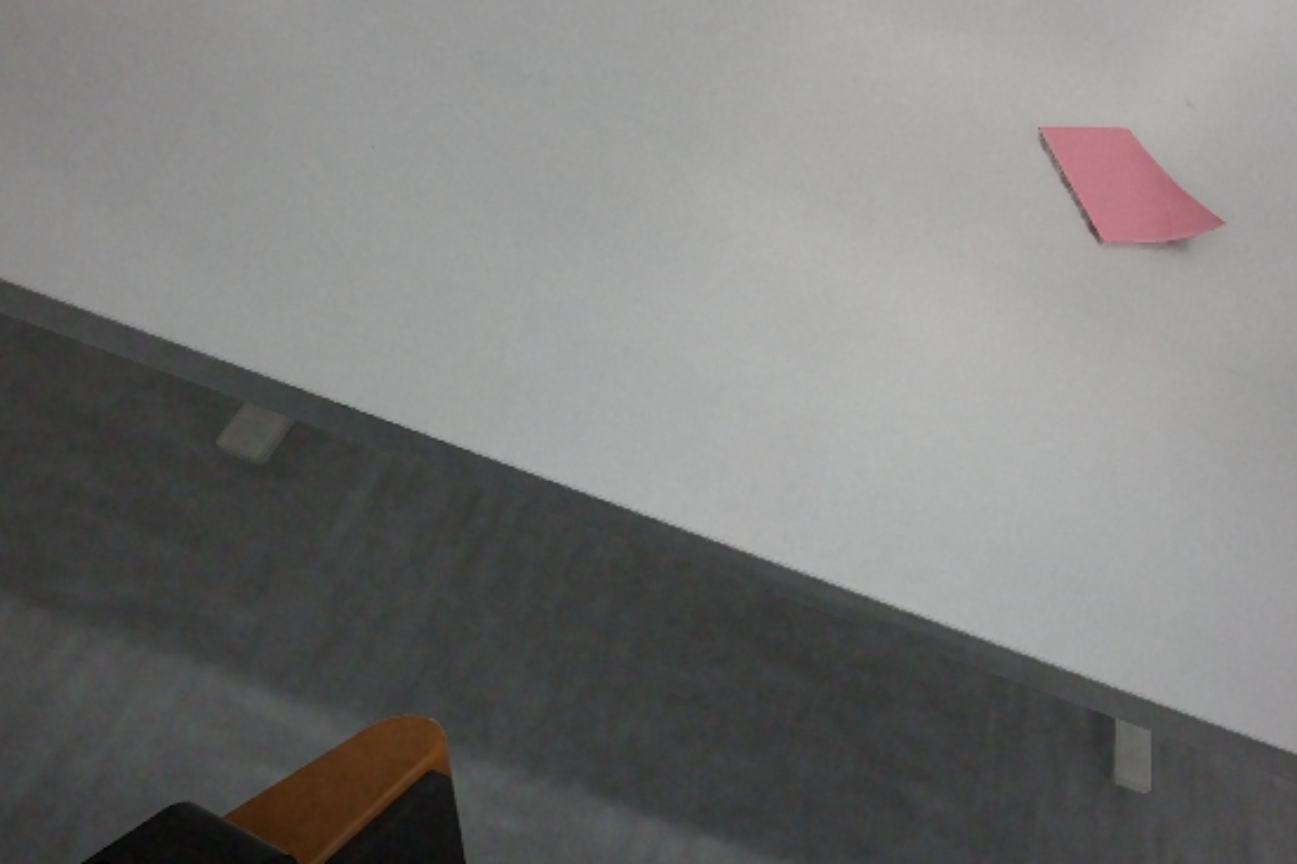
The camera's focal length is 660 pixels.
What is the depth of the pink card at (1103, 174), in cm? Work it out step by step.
Actual span ≈ 6.9 cm
Opposite edges: (1054, 127), (1172, 240)
Span in pixels = √((1172 − 1054)² + (240 − 127)²) = 163 px
Distance from the camera = focal length × actual span / span in pixels = 660 × 6.9 / 163 = 27.9 cm
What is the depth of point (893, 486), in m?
0.194
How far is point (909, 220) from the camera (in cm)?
24.2
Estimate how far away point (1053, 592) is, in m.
0.190
